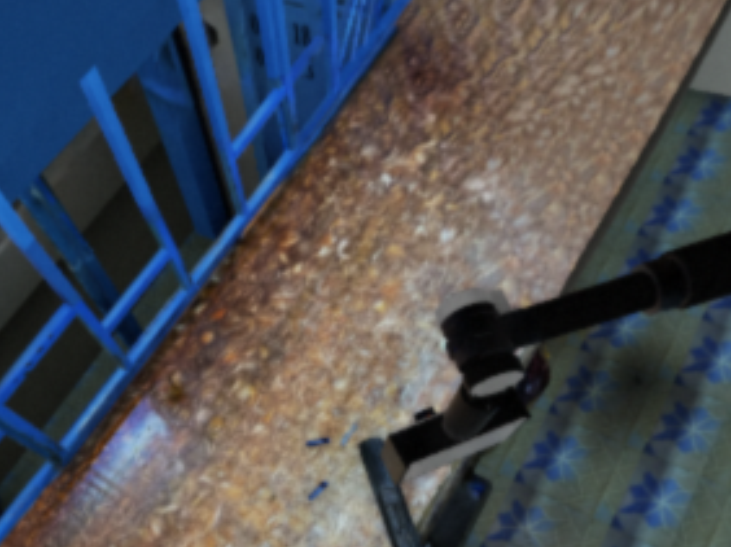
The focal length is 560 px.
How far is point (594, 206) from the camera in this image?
1232 millimetres

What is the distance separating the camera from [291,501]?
868 mm

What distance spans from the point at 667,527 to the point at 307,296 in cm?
145.9

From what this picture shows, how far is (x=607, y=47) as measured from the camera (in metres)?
1.478

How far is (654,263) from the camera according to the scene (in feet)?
1.874

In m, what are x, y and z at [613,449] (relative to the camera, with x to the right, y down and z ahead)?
(0.773, 0.622, 1.992)

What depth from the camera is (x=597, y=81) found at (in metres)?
1.420

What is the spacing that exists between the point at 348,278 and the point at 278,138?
110.7cm

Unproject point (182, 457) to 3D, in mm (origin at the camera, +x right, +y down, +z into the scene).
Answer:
(-332, 334, 910)

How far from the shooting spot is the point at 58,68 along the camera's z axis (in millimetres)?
652

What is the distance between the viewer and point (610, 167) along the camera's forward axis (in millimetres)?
1285

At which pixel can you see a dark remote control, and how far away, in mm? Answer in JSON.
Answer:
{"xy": [408, 545], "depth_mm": 830}

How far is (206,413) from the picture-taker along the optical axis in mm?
966

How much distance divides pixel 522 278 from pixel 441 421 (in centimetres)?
54.2

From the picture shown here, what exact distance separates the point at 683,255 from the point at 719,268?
0.028 meters
